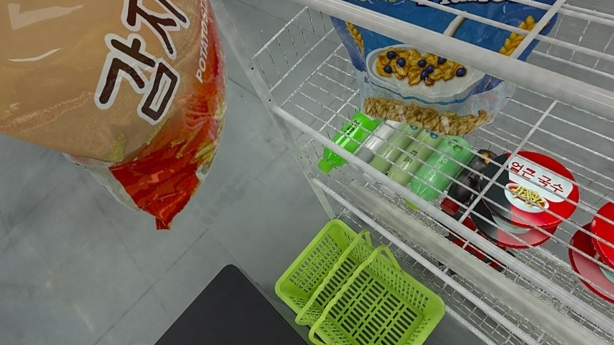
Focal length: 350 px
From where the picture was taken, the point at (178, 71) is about 0.149 meters away.
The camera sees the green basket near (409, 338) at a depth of 0.942 meters.
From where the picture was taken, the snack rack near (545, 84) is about 0.188 meters away.
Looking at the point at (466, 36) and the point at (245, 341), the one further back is the point at (245, 341).
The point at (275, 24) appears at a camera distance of 1.705 meters.
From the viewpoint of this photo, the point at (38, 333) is 1.261 meters away.
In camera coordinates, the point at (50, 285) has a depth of 1.346 meters.
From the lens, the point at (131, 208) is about 0.217 meters away.
